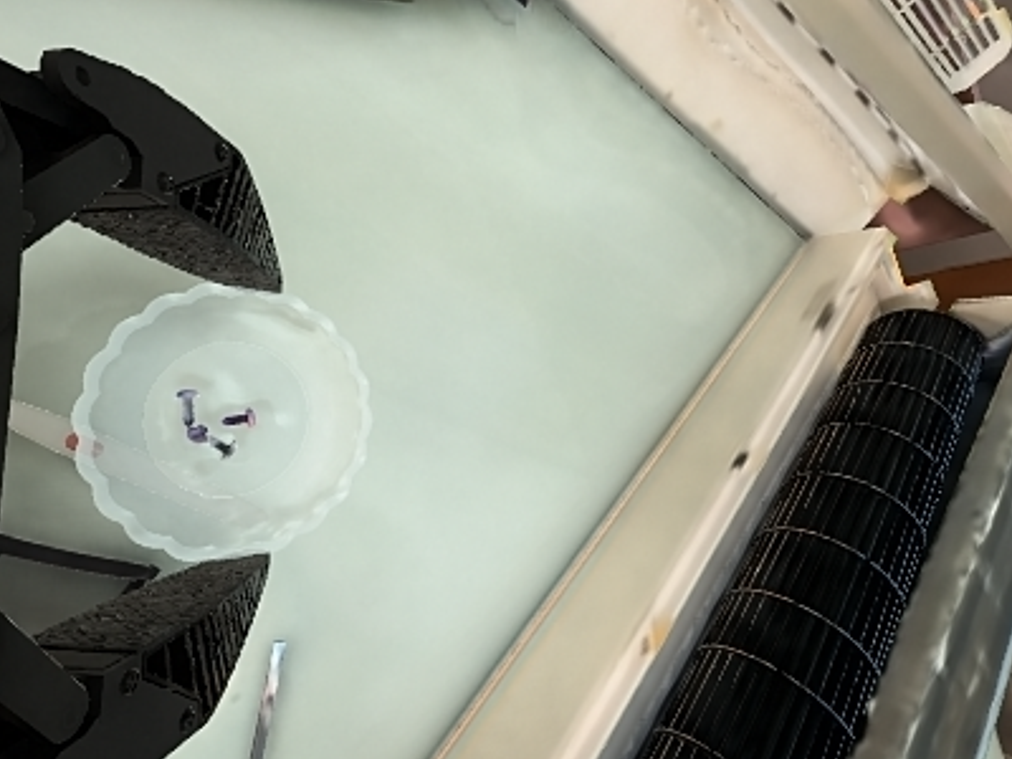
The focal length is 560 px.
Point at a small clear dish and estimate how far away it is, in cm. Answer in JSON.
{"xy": [266, 340], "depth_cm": 19.8}
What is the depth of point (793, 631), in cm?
31.1
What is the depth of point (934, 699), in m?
0.26
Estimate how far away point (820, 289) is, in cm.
45.8
